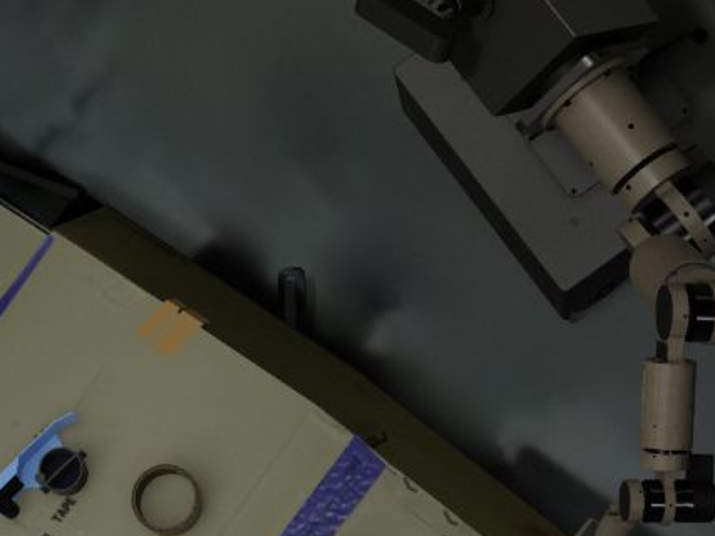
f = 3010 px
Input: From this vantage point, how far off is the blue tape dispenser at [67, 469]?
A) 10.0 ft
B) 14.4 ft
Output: B) 14.4 ft
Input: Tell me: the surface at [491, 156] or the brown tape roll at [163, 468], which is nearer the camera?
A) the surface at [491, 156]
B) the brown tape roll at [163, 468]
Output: B) the brown tape roll at [163, 468]
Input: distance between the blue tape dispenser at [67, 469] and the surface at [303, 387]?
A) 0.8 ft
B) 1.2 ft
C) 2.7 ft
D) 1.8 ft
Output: B) 1.2 ft
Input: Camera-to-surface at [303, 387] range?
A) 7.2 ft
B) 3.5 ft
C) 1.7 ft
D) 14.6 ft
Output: D) 14.6 ft
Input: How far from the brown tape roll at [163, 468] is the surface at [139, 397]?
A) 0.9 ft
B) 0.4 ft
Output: B) 0.4 ft
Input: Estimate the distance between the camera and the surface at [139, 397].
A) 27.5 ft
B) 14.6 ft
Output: B) 14.6 ft
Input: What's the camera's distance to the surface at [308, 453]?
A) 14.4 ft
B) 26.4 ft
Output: A) 14.4 ft
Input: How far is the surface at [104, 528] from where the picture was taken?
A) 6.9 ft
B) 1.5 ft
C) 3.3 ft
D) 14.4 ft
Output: D) 14.4 ft
